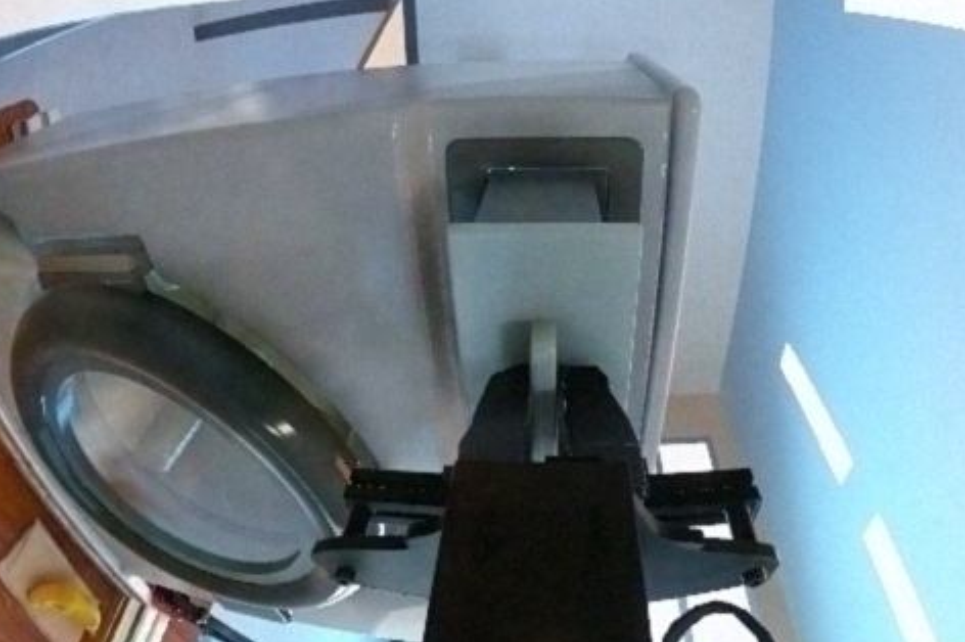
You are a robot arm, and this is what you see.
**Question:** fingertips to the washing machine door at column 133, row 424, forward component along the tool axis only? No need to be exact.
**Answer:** Approximately 4 cm.

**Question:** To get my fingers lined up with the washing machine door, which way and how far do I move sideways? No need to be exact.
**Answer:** It comes to 22 cm to the left.

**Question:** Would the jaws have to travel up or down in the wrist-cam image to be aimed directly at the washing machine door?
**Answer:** The answer is down.

